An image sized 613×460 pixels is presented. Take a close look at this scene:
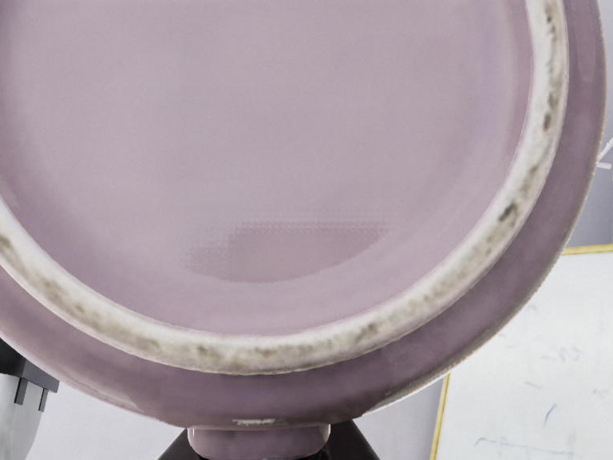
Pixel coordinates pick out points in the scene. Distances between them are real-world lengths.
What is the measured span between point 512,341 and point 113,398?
0.634 m

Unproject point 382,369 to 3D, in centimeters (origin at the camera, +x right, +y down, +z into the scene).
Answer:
(0.8, 1.5, 9.1)

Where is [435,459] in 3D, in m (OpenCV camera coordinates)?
(0.109, 0.194, 0.717)

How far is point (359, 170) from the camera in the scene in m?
0.095

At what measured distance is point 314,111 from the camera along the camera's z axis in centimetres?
9.5

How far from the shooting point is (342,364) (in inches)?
3.53

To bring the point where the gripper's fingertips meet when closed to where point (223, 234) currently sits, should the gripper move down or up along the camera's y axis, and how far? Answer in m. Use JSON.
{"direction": "up", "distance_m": 0.025}

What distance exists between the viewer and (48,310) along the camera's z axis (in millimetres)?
89

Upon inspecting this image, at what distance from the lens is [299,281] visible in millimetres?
93

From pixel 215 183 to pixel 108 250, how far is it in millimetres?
14

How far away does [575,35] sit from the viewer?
0.094 meters

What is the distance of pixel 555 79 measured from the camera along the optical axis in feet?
0.301

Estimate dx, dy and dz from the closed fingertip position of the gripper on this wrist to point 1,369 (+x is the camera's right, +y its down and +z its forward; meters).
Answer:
(-0.129, 0.035, 0.234)

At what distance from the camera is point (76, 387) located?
0.093m

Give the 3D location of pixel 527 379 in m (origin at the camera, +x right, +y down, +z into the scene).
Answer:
(0.174, 0.118, 0.668)

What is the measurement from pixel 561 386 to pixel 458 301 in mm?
589

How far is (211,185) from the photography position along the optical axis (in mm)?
94

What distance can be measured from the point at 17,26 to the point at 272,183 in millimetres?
33

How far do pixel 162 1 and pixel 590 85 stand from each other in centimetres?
4.9

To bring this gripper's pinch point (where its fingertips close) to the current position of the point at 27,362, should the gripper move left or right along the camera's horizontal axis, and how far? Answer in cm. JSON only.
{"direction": "left", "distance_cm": 12.0}

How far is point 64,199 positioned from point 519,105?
5.1 cm

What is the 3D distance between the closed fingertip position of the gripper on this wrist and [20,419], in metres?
0.284
